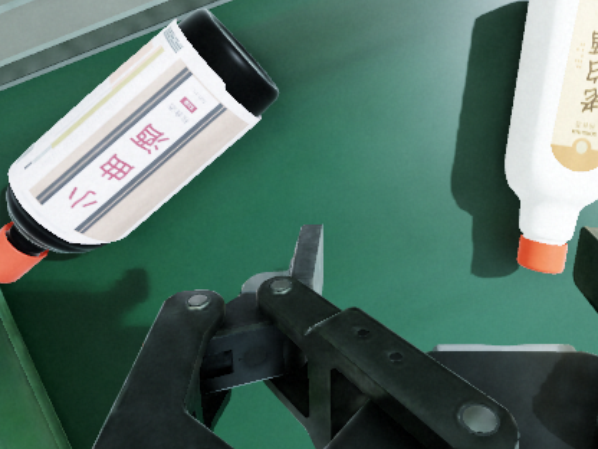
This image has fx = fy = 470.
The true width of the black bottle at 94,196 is seven centimetres.
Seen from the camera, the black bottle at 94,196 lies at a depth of twenty-six centimetres.
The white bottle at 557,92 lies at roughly twenty-seven centimetres from the camera.
